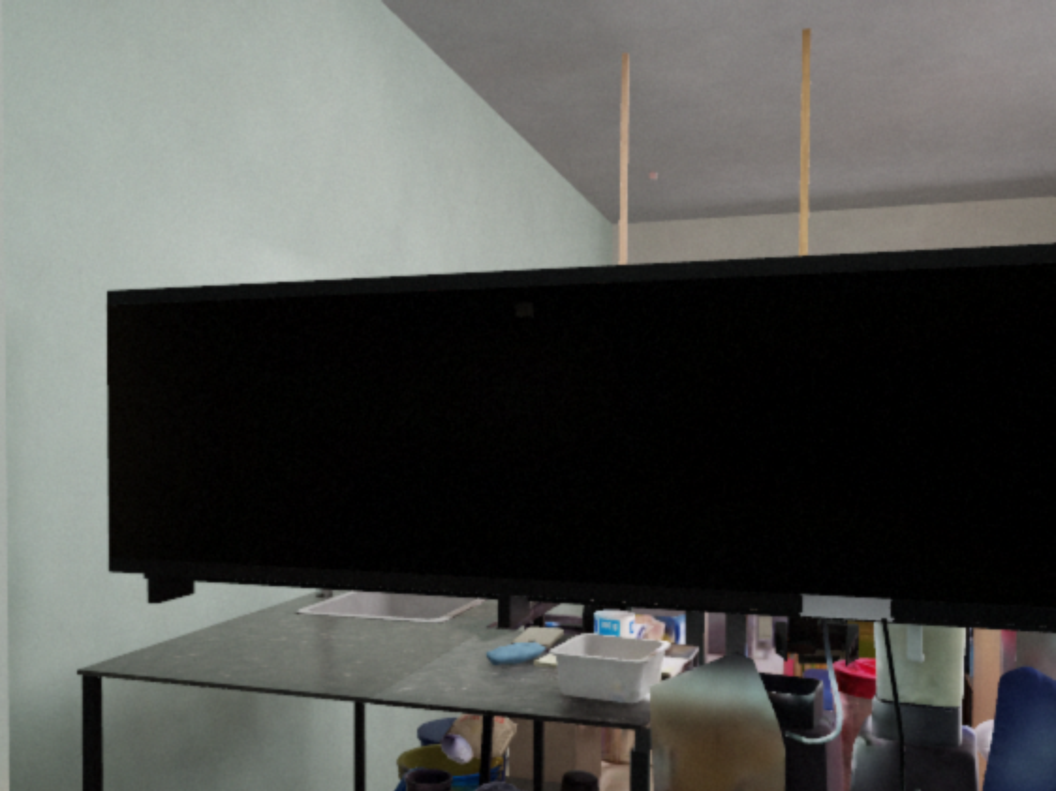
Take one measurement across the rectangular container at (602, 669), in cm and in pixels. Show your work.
Real span ≈ 18.1 cm
Edges: (556, 662), (661, 673)
Apparent span = √((661 − 556)² + (673 − 662)²) = 106 px
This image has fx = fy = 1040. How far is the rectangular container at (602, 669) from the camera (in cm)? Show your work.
Distance from the camera = focal length × real span / apparent span = 1040 × 18.1 / 106 = 177.6 cm
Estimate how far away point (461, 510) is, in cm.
158.9
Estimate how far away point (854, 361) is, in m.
1.397
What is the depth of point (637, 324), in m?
1.493
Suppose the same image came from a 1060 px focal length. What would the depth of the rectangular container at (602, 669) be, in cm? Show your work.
Distance from the camera = focal length × real span / apparent span = 1060 × 18.1 / 106 = 181.0 cm
